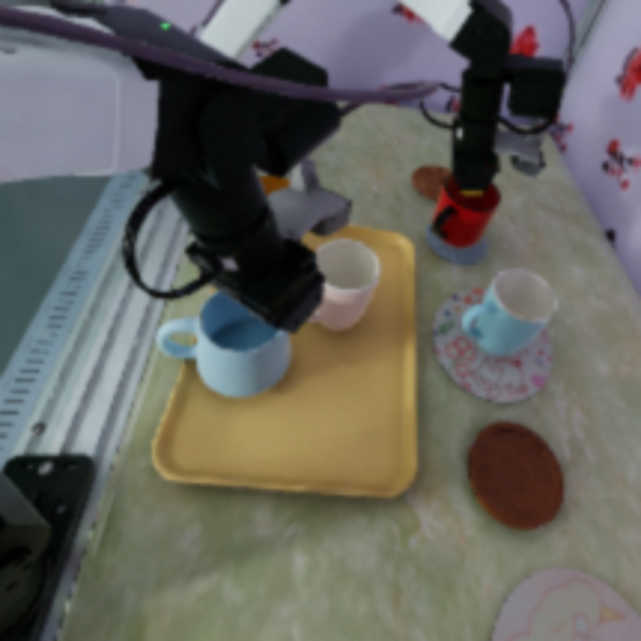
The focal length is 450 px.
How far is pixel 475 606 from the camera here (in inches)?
18.19

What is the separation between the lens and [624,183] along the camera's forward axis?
714 millimetres

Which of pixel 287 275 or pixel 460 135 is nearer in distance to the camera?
pixel 287 275

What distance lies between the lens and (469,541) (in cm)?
48.9

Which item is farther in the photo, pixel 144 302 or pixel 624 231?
pixel 624 231

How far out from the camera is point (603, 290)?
67.6 cm

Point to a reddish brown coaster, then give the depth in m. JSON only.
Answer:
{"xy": [532, 502], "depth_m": 0.499}

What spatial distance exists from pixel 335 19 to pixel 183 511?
89.3cm

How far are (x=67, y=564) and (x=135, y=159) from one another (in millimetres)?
395

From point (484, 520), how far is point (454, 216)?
375mm

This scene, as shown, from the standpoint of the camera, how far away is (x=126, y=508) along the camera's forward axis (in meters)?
0.499

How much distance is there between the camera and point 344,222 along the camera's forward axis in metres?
0.407

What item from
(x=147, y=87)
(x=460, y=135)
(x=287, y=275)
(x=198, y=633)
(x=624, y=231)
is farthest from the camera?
(x=624, y=231)

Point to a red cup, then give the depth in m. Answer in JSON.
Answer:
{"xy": [451, 207], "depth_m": 0.602}

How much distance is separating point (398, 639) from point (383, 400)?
0.211 metres

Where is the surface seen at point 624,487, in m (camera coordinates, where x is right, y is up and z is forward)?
(0.363, -0.182, 0.519)

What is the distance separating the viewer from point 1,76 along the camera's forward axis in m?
0.158

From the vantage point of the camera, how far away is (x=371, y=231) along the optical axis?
2.255 feet

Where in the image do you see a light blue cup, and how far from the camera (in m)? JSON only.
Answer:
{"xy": [523, 311], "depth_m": 0.587}

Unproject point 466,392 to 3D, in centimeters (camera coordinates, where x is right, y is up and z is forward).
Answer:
(19.5, -7.5, 57.2)
